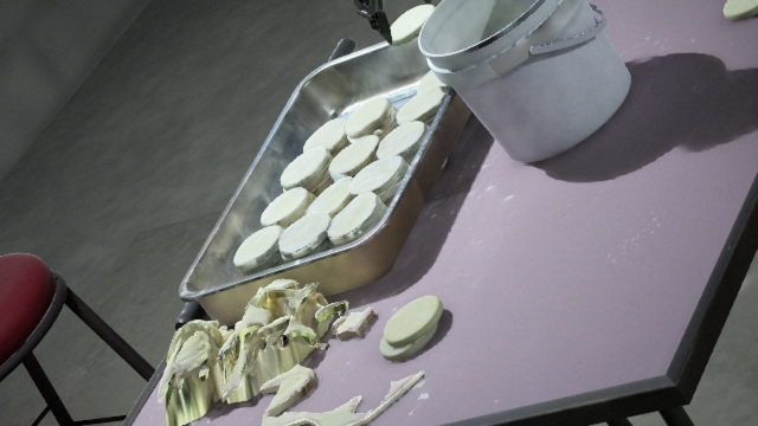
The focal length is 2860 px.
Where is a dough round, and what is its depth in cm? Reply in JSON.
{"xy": [303, 239], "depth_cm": 336.8}
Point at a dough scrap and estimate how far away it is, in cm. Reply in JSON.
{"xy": [258, 318], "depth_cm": 329.6}
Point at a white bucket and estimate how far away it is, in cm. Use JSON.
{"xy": [506, 55], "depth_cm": 323.5}
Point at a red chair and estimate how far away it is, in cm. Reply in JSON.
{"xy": [29, 282], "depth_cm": 478.1}
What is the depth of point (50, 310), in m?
4.772
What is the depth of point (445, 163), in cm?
347.7
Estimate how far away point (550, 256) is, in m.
3.136
